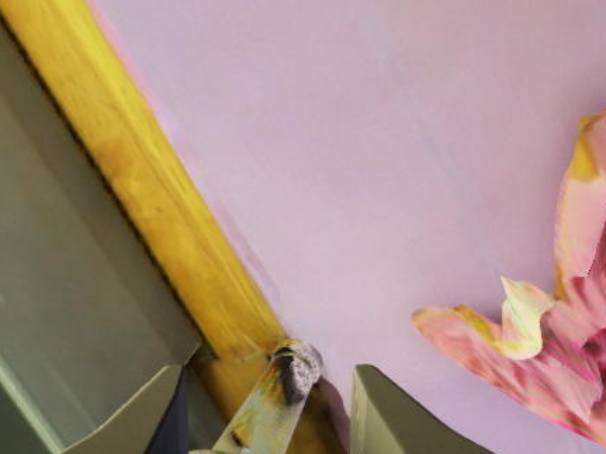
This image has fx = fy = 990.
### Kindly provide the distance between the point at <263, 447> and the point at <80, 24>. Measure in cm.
15.3 centimetres

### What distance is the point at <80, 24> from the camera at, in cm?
33.2 centimetres

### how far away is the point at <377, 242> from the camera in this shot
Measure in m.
0.333 metres

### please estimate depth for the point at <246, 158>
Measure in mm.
333 millimetres

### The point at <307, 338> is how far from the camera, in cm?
36.1 centimetres

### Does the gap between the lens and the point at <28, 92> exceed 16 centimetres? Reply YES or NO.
YES

